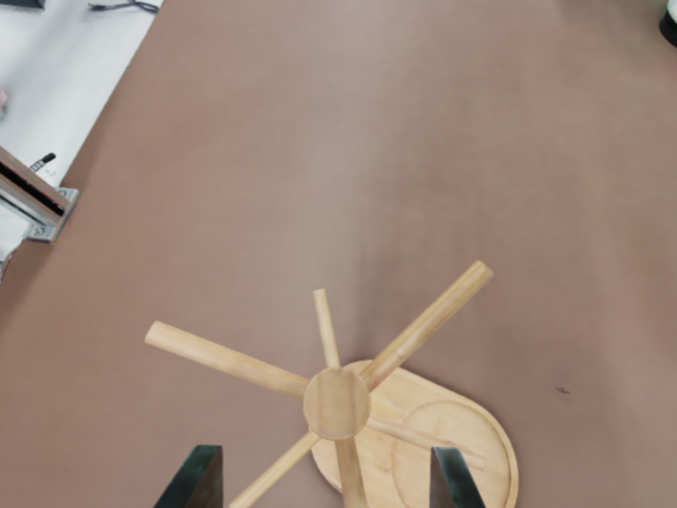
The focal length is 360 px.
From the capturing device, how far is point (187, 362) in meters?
0.420

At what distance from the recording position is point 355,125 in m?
0.563

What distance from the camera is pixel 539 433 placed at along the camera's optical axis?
38.5cm

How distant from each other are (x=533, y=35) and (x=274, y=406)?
0.753m

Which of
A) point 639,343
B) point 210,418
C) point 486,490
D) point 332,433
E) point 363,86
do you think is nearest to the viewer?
point 332,433

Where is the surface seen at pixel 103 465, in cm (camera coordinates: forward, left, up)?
(37.9, 24.2, -21.8)

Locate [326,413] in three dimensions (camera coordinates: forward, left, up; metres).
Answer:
(0.128, 0.004, -0.056)

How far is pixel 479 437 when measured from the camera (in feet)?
1.231

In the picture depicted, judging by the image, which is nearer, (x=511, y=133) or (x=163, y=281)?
(x=163, y=281)

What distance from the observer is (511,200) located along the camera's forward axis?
50.5 cm

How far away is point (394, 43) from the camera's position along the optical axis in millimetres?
642

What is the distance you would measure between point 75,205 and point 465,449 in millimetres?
558

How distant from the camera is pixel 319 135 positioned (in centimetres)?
55.6

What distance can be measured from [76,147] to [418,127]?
0.534 metres

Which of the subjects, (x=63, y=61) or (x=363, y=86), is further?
(x=63, y=61)

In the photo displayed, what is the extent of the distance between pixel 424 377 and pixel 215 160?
417 millimetres

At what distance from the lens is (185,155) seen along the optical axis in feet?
1.778
